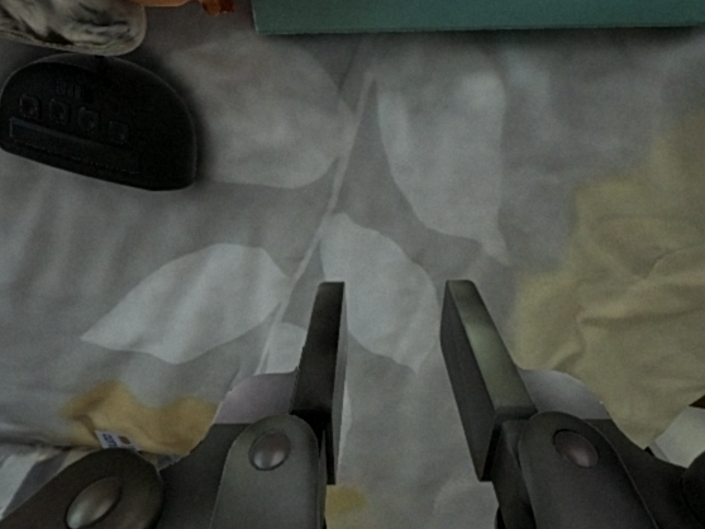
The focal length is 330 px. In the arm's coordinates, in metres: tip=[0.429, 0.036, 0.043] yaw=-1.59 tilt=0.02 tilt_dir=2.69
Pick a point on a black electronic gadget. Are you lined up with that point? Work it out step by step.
Black electronic gadget: pixel (44, 108)
Spot straight below the gripper: (380, 167)
Offset right in the image ≈ -0.184 m
Offset up in the image ≈ 0.036 m
Image right, in the arm's axes = (cos(yaw), sin(yaw)) = (cos(-1.59), sin(-1.59)) = (-0.019, -1.000)
Image up, in the arm's axes = (-sin(yaw), cos(yaw)) = (1.000, -0.019)
Move = offset right × image right + offset up × image up = -0.184 × (-0.019, -1.000) + 0.036 × (1.000, -0.019) = (0.039, 0.183) m
Goal = tip + move = (0.429, 0.036) + (0.039, 0.183) = (0.468, 0.219) m
Length of the move = √(0.039² + 0.183²) = 0.187 m
Lined up (within 0.02 m)? 0.187 ≥ 0.02, so no
